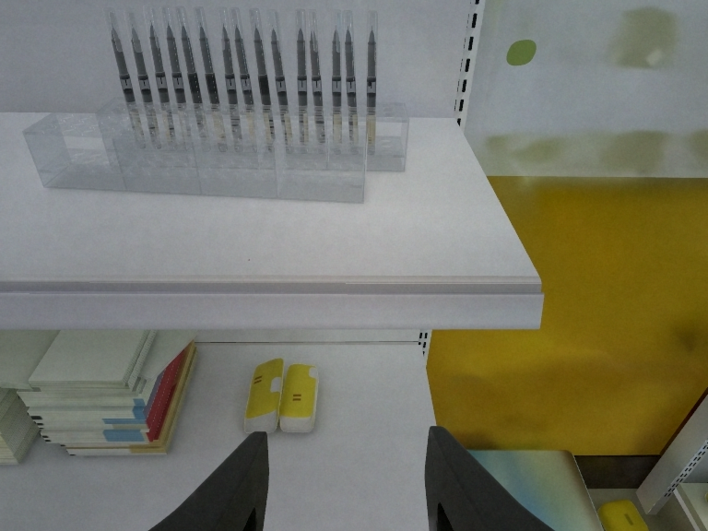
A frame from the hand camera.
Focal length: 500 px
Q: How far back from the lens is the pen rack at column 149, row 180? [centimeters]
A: I'd estimate 48 centimeters.
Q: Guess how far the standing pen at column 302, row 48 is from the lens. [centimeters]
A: It's 48 centimeters away.
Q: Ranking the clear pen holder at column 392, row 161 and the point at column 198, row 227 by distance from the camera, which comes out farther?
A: Probably the clear pen holder at column 392, row 161.
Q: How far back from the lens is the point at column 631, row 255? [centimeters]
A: It's roughly 92 centimeters from the lens.
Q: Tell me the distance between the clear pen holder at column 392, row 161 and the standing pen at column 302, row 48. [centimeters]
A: I'd say 14 centimeters.
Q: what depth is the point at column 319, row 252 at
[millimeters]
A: 393 millimeters or so.
